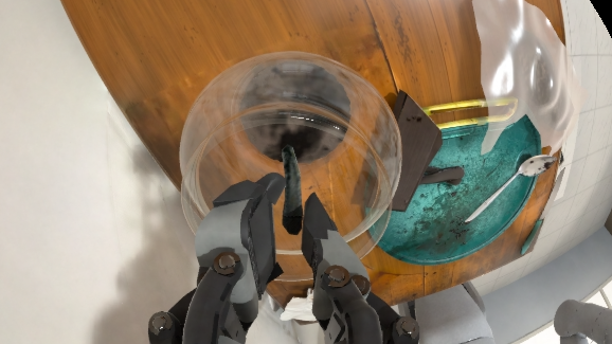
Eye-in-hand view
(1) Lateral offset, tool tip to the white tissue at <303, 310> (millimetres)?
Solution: 25 millimetres to the right, approximately.
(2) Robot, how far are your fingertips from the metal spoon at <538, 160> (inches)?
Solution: About 15 inches straight-line.
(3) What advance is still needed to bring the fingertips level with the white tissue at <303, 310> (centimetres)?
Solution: Approximately 11 centimetres.
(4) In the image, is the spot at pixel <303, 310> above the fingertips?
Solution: No.
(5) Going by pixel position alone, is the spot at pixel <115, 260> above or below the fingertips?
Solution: The spot at pixel <115, 260> appears below the fingertips in the 2D image.
